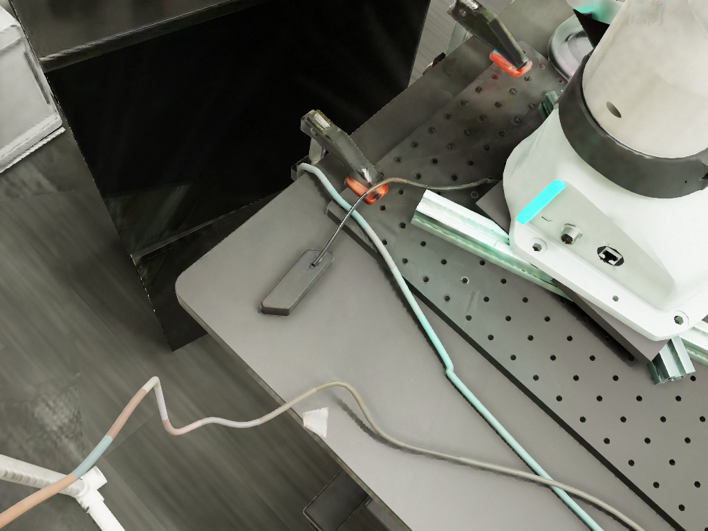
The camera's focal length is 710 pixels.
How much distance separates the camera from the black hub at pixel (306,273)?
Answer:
Roughly 61.4 centimeters.
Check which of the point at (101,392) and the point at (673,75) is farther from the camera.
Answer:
The point at (101,392).
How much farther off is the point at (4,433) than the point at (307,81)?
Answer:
Roughly 50.6 centimeters.
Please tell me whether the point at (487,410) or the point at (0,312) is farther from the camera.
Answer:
The point at (0,312).
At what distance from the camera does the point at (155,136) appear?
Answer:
Roughly 91.2 centimeters.
